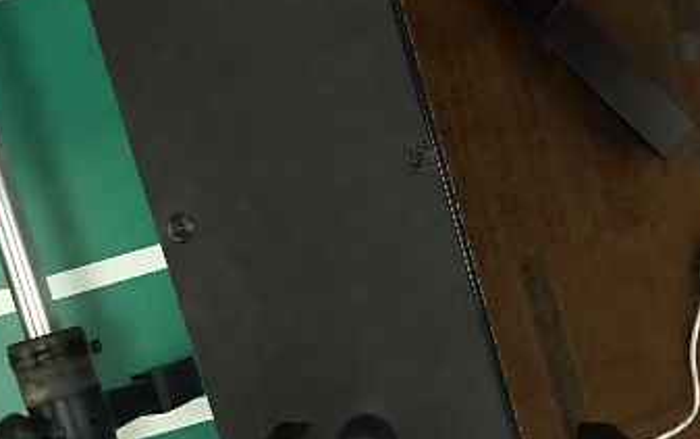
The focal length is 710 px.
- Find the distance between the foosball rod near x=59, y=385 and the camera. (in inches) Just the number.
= 12.5
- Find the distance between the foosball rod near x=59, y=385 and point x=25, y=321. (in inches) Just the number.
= 1.3
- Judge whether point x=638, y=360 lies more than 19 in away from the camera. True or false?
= True.
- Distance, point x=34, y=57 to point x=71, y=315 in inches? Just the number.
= 5.6
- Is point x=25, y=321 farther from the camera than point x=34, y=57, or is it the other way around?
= point x=34, y=57
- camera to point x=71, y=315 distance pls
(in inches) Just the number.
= 16.2
